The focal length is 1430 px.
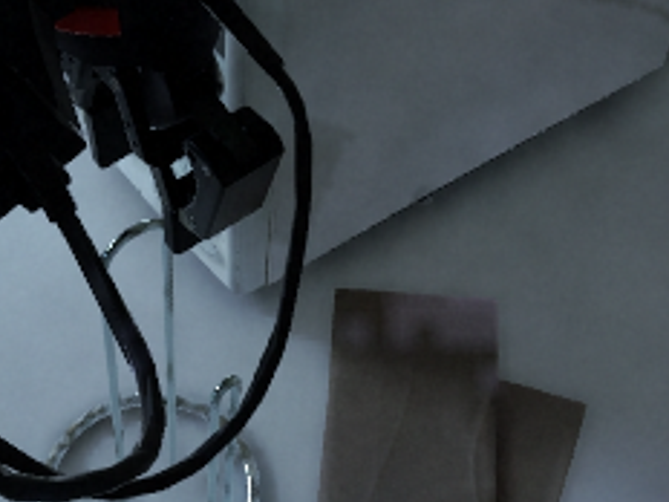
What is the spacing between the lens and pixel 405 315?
0.939m

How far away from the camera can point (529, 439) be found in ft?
2.942

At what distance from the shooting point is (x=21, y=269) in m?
0.942

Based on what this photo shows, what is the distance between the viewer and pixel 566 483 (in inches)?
34.85

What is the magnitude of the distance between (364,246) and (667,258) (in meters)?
0.210

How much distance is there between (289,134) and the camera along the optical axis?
80.2 centimetres

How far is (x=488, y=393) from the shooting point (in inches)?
35.76

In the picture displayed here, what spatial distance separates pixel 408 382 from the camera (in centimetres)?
91.1

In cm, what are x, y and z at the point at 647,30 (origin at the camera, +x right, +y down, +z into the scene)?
(21.8, -15.4, 98.9)

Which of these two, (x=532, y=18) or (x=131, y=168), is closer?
(x=532, y=18)

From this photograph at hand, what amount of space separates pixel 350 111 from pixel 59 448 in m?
0.268

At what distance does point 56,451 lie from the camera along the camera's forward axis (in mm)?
865

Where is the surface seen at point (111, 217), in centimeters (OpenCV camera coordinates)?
(-15.1, -2.3, 96.8)

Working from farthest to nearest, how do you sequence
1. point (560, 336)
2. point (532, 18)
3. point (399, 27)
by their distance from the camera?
point (560, 336) > point (532, 18) > point (399, 27)

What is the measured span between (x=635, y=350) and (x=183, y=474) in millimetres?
592

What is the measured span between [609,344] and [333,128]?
0.253 meters
